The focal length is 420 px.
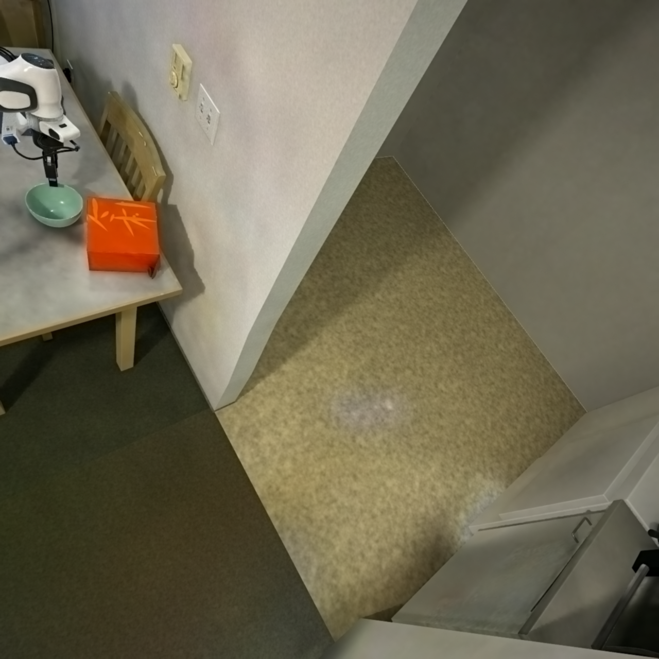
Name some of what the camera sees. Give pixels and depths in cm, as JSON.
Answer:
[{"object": "mint green bowl", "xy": [59, 204], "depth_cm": 137.3}, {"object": "wooden chair", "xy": [126, 122], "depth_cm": 153.0}, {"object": "orange box", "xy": [117, 231], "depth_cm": 130.5}]

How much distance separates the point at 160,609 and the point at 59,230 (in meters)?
1.40

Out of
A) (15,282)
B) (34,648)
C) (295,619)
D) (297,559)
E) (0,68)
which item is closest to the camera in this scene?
(0,68)

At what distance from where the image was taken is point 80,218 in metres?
1.39

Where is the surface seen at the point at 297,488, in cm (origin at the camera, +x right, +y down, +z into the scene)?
(-15.2, 75.2, 200.5)

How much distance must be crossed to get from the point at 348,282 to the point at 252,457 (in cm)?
129.7

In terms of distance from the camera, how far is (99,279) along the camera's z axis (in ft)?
4.32

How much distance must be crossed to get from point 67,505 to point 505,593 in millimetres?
1625

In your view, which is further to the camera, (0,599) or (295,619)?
(295,619)

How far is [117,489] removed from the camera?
5.640 ft

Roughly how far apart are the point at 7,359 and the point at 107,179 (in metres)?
0.91

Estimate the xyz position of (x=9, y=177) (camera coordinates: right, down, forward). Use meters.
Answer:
(-1.028, -0.486, 1.362)

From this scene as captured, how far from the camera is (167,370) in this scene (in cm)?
203.2

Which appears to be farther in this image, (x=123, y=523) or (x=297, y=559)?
(x=297, y=559)

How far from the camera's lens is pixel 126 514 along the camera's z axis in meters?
1.69

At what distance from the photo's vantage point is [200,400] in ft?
6.64

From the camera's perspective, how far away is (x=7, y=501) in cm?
156.6

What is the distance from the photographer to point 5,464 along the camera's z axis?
1.61 metres
